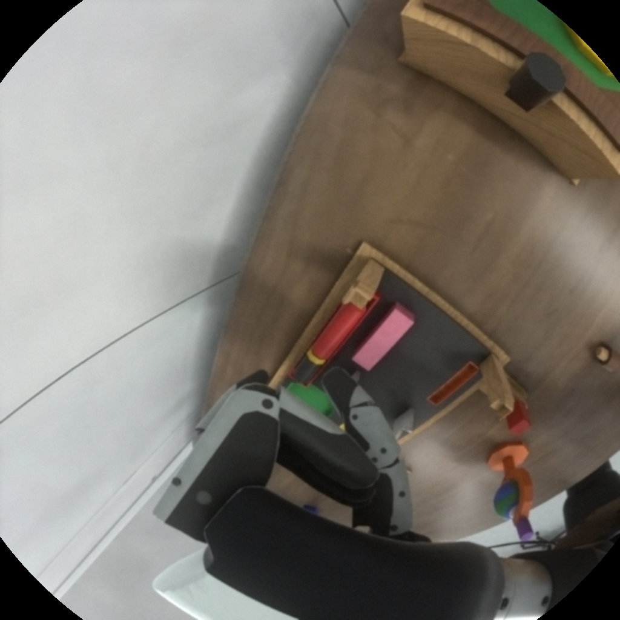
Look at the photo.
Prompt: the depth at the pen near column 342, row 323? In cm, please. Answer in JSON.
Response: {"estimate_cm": 19.9}

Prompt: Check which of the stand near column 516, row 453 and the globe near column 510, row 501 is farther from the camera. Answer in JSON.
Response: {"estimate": "stand"}

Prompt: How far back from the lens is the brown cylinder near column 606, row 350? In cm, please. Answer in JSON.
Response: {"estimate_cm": 13.2}

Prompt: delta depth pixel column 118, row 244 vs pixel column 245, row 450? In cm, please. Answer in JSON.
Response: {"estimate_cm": 10.5}

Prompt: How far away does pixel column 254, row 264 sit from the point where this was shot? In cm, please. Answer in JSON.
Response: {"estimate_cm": 24.9}

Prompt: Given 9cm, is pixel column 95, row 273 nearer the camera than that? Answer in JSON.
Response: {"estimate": false}

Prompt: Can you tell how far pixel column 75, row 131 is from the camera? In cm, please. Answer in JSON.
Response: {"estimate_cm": 7.9}

